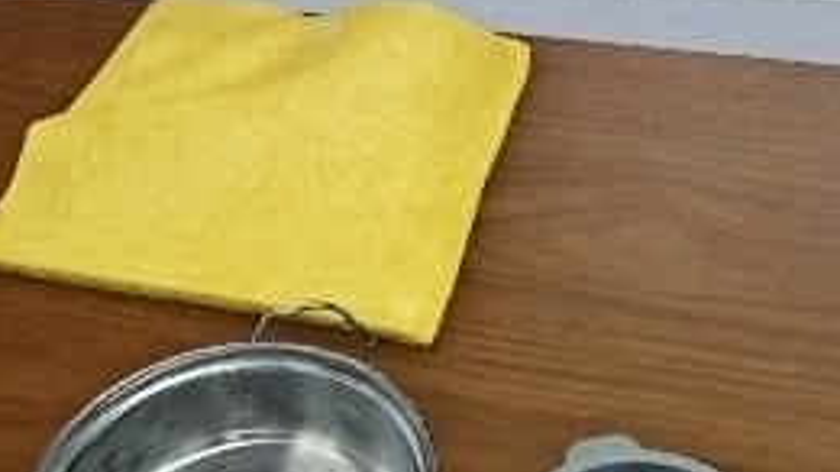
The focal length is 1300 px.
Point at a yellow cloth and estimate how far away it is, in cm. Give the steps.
Pixel: (289, 121)
Edge pixels: (68, 113), (483, 185)
Apparent size = √((483 - 68)² + (185 - 113)²) = 421 px
Physical size ≈ 13.6 cm
Depth = focal length × physical size / apparent size = 1300 × 13.6 / 421 = 42.0 cm
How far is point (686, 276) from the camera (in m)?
0.402
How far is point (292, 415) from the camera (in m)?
0.356
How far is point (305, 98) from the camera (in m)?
0.439
